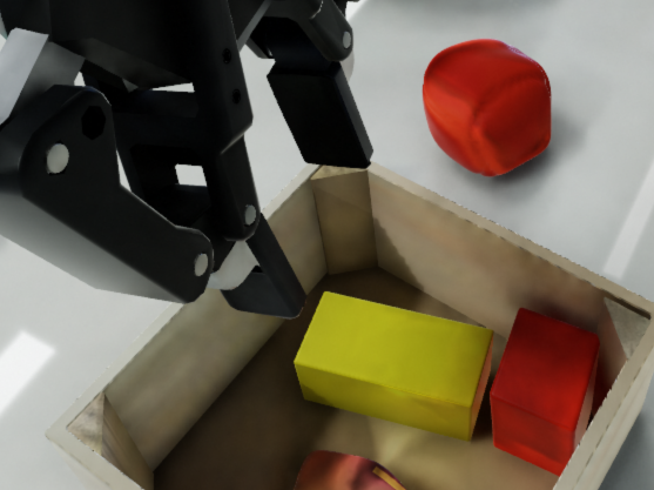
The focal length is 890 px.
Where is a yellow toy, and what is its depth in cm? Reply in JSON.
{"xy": [424, 358], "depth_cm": 29.2}
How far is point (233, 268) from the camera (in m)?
0.20
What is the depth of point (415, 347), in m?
0.29
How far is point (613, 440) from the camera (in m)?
0.27
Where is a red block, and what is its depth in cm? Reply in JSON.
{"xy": [540, 404], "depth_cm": 27.1}
